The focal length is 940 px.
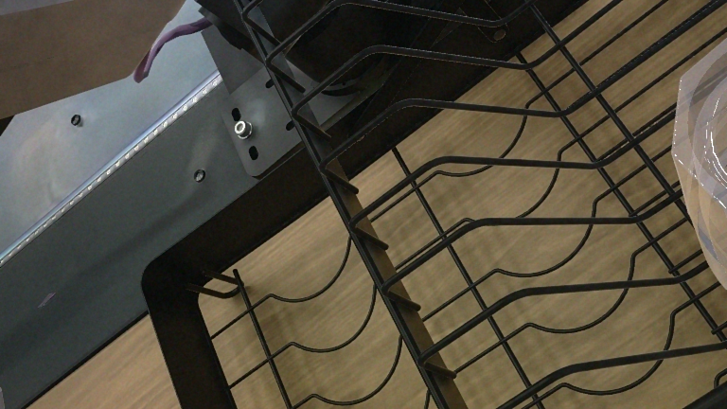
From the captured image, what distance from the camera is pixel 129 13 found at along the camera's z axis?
0.336 ft

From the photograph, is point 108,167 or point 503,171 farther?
point 108,167

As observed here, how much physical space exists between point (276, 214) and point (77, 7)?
46.8 cm

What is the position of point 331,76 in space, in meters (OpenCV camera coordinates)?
(-0.009, -0.038, 0.278)

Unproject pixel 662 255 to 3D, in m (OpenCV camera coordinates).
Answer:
(0.143, 0.024, 0.451)

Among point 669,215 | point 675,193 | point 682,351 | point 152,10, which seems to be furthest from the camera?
point 669,215

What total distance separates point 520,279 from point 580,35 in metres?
0.15

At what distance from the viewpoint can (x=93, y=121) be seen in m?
0.74

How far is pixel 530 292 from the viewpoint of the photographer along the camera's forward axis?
230mm

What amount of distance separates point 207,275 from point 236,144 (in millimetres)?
93

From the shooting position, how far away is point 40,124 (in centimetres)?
77.1

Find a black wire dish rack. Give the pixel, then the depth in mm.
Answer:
[180, 327], 556 mm

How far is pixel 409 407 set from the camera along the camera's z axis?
52.2 centimetres

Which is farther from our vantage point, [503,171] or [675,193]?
[503,171]

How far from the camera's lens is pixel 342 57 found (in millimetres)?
545

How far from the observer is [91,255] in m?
0.69

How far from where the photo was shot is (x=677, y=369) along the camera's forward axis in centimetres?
45.6

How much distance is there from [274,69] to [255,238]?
0.931ft
